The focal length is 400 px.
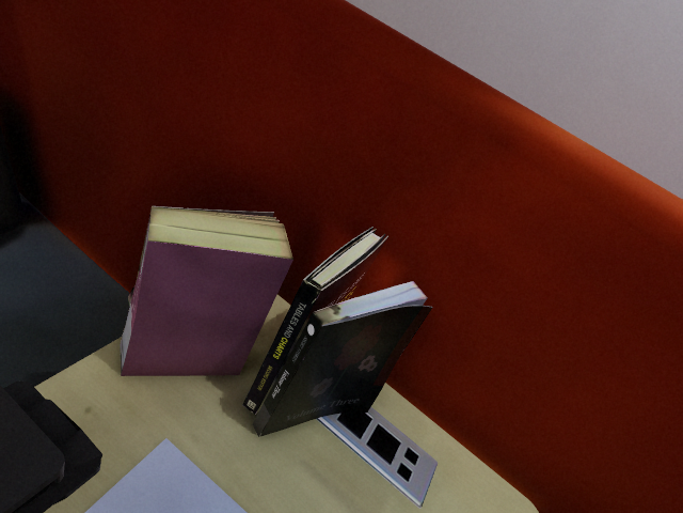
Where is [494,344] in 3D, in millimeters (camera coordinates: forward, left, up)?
(483, -184, -106)

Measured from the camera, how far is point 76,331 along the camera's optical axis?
2.396 feet

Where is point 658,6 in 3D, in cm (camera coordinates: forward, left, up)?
(47.0, -37.1, 29.1)

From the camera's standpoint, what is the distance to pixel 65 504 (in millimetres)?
342

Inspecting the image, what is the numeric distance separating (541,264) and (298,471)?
34.3cm

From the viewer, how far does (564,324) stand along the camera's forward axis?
43.4 cm

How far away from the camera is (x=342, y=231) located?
0.532m

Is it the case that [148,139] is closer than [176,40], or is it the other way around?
[176,40]

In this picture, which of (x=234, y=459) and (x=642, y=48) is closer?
(x=234, y=459)

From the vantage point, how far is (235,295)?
40.2cm

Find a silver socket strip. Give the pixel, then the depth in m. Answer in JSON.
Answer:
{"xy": [374, 434], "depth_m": 0.509}

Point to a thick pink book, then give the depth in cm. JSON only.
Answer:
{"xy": [195, 288], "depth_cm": 38.2}

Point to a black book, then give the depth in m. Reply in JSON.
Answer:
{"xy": [380, 323], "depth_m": 0.400}

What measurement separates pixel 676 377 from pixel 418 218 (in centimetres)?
30.0

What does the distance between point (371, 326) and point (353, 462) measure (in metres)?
0.191

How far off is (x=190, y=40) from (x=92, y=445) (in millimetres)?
516

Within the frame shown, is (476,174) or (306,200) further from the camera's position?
(306,200)

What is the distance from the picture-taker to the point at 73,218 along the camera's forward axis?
86.9cm

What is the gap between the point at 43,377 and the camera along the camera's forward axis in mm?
654

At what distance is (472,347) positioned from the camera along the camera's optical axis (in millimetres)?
500
